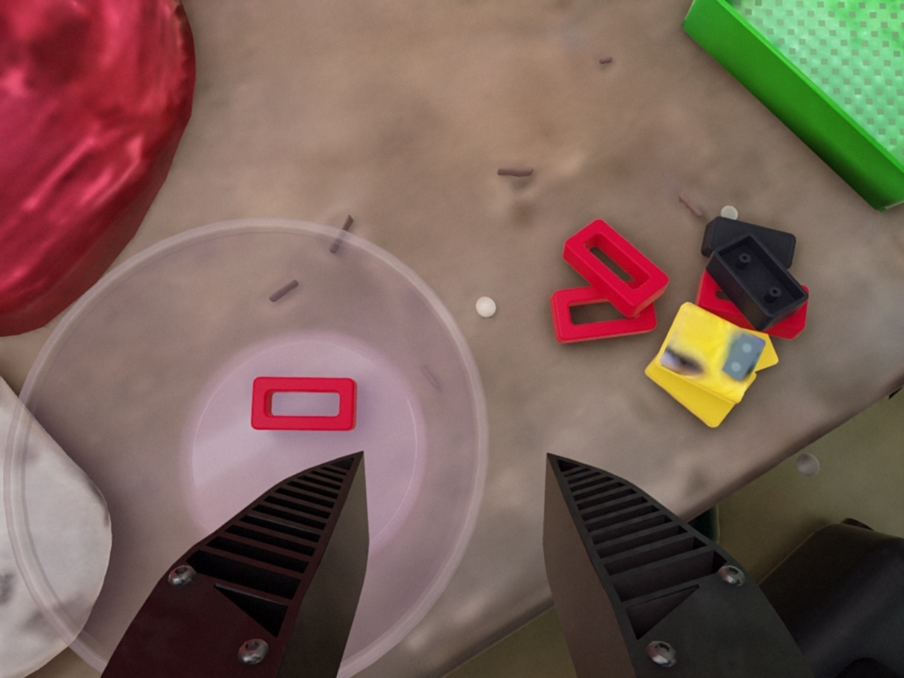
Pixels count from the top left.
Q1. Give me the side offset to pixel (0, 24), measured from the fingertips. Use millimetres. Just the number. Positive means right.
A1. -166

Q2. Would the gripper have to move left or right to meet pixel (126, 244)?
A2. left

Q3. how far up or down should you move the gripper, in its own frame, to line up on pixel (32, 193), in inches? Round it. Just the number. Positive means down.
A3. -2

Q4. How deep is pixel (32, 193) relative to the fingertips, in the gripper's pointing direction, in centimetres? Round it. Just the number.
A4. 15

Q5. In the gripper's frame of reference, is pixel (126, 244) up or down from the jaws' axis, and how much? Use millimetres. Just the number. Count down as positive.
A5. -27

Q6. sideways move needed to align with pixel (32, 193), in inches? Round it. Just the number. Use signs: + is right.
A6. -7

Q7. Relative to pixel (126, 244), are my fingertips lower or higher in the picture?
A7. lower

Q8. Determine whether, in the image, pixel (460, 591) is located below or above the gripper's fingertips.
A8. below

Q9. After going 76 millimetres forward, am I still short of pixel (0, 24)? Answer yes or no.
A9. yes

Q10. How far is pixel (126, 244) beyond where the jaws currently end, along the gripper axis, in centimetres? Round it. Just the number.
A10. 18

